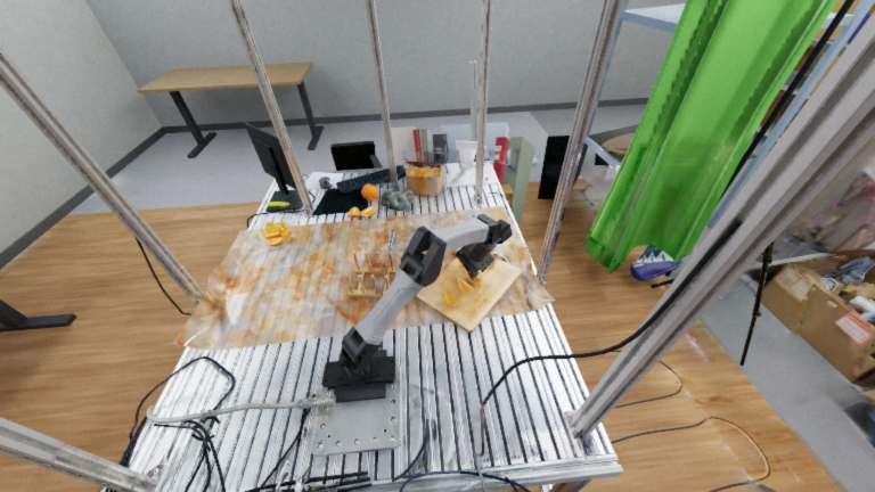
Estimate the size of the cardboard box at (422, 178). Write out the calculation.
Real span ≈ 19.4 cm
Edge pixels: (405, 178), (444, 178)
Span in pixels = 444 − 405 = 39 px
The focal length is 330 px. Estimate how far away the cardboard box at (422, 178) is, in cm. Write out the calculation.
Distance from the camera = focal length × real span ÷ span in pixels = 330 × 19.4 ÷ 39 = 164.2 cm
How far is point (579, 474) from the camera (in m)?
0.769
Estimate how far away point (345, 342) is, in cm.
84.2
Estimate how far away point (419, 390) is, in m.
0.925
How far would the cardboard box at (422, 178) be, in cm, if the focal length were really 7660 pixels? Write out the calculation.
Distance from the camera = focal length × real span ÷ span in pixels = 7660 × 19.4 ÷ 39 = 3810.4 cm
